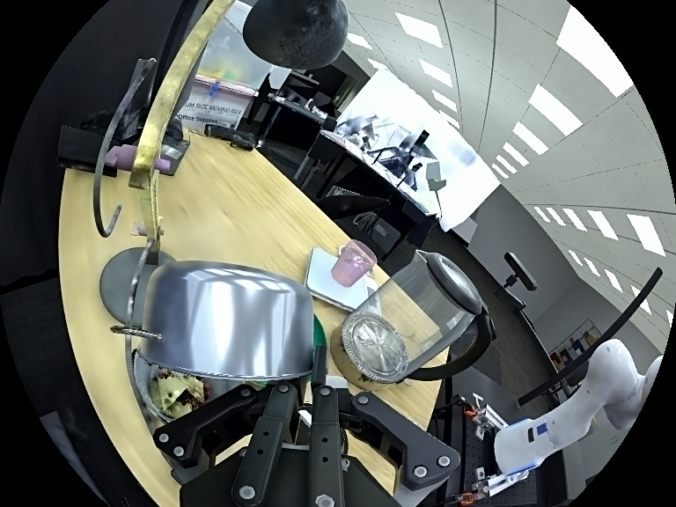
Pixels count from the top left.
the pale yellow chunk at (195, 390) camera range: 20.2 centimeters
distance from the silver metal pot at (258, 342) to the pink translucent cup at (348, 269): 38.8 centimeters
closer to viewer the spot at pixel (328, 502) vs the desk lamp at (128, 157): the spot at pixel (328, 502)
